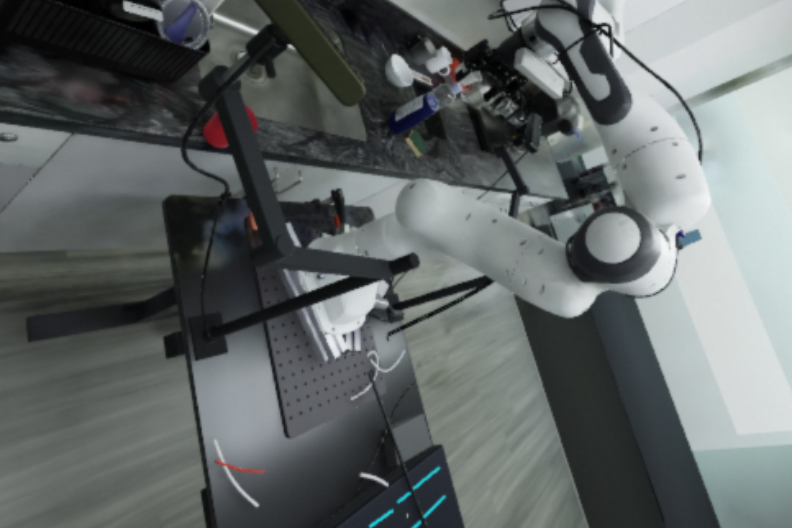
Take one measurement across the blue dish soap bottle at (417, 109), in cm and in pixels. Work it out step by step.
Actual span ≈ 24.0 cm
Endpoints: (388, 128), (450, 89)
Apparent span = √((450 - 388)² + (128 - 89)²) = 73 px
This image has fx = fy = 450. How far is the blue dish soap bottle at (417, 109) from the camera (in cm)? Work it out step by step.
Depth = focal length · actual span / apparent span = 450 · 24.0 / 73 = 147.9 cm
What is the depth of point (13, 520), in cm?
112.4
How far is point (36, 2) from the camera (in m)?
0.597
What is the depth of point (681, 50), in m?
1.874
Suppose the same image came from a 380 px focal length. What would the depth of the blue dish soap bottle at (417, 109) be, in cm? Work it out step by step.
Depth = focal length · actual span / apparent span = 380 · 24.0 / 73 = 124.9 cm
